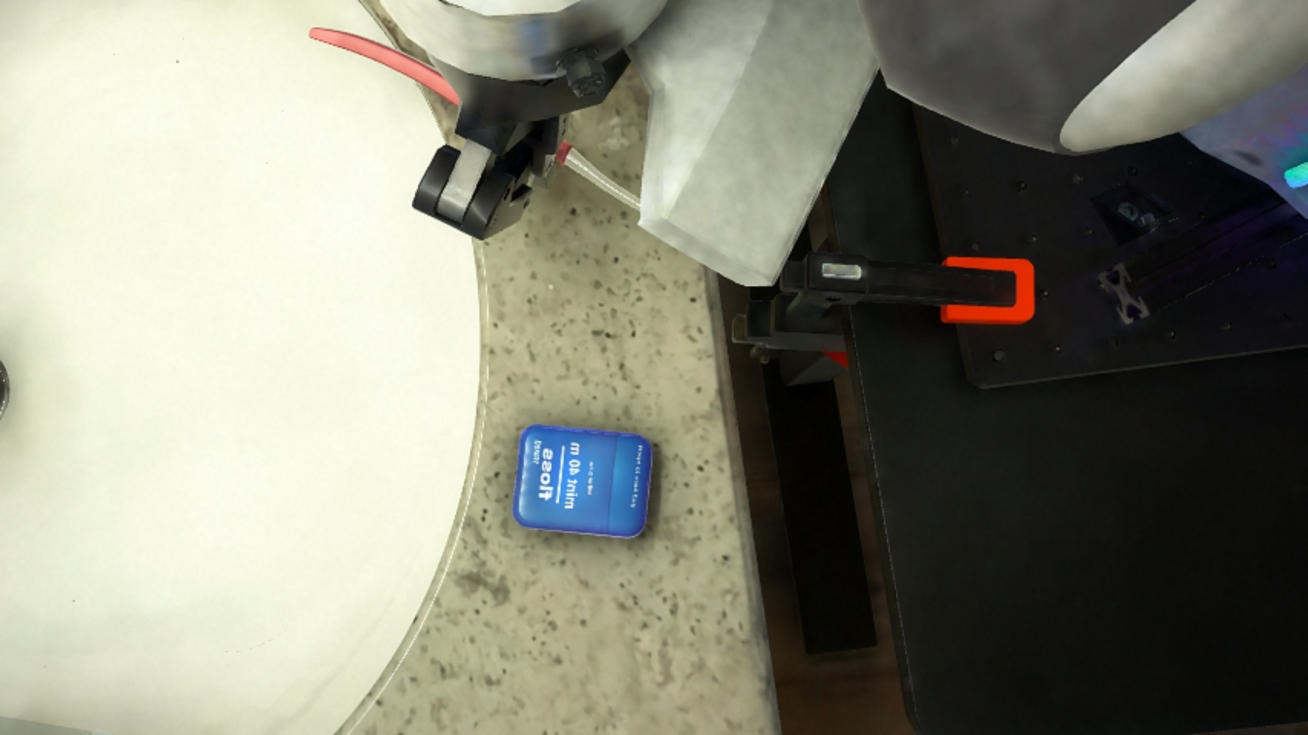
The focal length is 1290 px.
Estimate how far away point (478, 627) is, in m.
0.507
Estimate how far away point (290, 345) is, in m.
0.654
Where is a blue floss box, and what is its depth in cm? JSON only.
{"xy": [570, 490], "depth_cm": 49.8}
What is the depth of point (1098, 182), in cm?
58.9
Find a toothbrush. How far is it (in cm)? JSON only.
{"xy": [398, 60], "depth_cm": 53.8}
